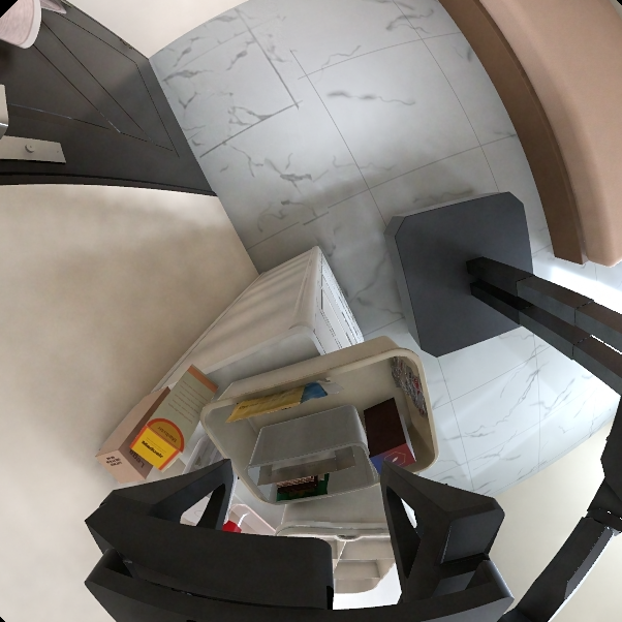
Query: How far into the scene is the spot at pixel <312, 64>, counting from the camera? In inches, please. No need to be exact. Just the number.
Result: 41
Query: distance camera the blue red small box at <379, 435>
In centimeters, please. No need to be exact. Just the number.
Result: 32
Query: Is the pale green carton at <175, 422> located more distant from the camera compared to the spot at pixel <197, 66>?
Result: no
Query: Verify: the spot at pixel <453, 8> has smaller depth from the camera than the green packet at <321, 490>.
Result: no
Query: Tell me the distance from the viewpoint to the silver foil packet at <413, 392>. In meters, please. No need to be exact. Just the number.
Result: 0.30
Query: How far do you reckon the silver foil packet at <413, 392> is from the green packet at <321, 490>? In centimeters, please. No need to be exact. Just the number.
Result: 17
